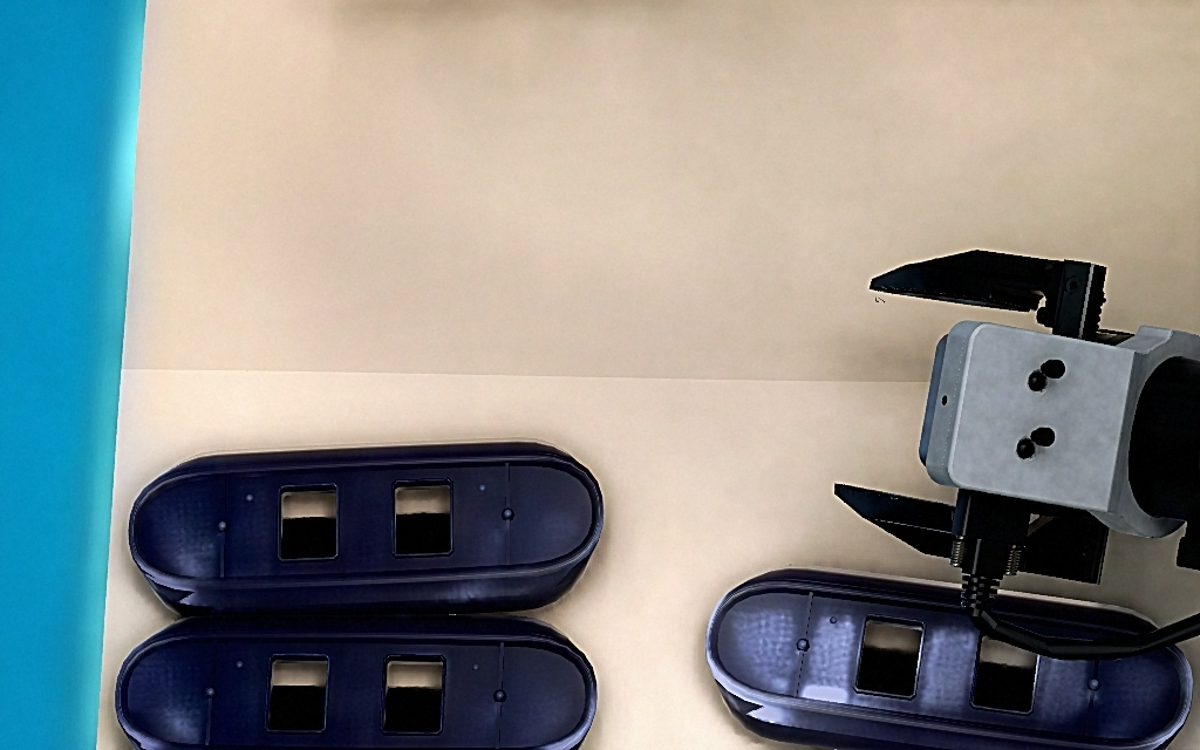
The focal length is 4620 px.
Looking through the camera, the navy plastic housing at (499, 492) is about 1.5 metres away.
